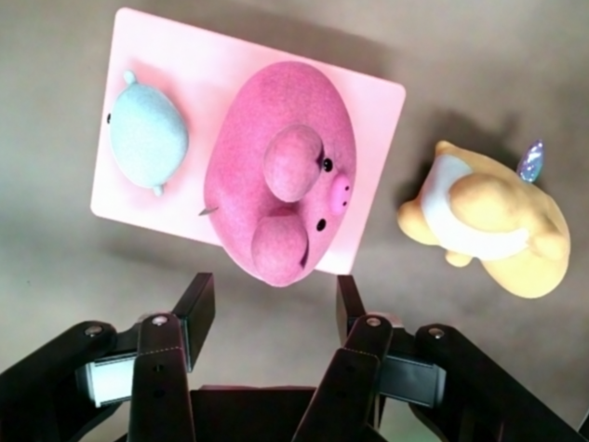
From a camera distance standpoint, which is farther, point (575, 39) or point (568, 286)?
point (568, 286)

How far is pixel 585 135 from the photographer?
466 millimetres

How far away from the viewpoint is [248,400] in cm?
8.4

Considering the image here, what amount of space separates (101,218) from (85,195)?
1.48 inches

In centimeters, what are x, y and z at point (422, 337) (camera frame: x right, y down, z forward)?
(3.8, 3.4, 10.6)

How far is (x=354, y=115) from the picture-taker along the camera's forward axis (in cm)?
36.6

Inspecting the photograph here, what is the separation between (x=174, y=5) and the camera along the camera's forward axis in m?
0.433

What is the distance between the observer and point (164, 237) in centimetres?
51.2

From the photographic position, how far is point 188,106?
1.201 ft

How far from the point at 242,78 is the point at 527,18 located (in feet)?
1.208

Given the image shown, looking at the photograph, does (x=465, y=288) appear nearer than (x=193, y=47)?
No

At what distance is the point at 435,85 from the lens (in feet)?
1.485

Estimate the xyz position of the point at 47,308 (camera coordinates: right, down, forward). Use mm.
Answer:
(-372, 131, 543)

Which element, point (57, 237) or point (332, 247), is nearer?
point (332, 247)

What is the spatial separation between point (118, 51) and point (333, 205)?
10.87 inches

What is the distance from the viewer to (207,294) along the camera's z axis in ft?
0.484

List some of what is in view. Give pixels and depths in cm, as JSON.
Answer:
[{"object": "pink doll", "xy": [269, 221], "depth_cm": 21.1}, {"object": "yellow doll", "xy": [512, 234], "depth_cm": 37.1}, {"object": "small light blue doll", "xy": [152, 152], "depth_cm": 31.9}]

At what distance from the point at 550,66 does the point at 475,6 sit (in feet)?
0.413
